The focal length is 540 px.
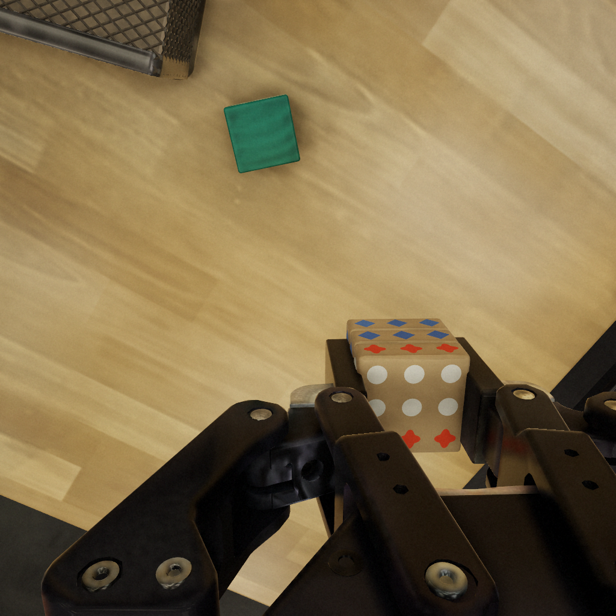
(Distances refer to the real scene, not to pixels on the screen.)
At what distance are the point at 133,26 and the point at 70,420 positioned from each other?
0.20 metres

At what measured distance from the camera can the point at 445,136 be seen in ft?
0.79

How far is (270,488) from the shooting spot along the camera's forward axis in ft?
0.40

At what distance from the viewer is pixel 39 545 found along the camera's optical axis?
4.063 feet

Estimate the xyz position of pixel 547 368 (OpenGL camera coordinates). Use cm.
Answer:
(12.7, -3.2, -28.7)

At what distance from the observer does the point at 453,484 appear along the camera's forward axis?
314mm

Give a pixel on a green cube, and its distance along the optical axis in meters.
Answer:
(249, 132), 0.211 meters

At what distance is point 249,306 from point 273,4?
132 mm

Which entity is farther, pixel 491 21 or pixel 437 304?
pixel 437 304

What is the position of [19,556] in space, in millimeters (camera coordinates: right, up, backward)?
(-666, -574, -1248)

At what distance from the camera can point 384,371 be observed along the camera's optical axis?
142 mm

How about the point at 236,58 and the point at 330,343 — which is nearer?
the point at 330,343

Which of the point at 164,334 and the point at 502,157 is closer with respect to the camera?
the point at 502,157

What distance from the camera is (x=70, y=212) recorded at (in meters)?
0.24

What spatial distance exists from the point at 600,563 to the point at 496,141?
20.7 cm

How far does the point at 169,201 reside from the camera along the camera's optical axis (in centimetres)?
24.5

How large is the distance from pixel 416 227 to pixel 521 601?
0.20 m

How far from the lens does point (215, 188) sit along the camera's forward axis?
24.4cm
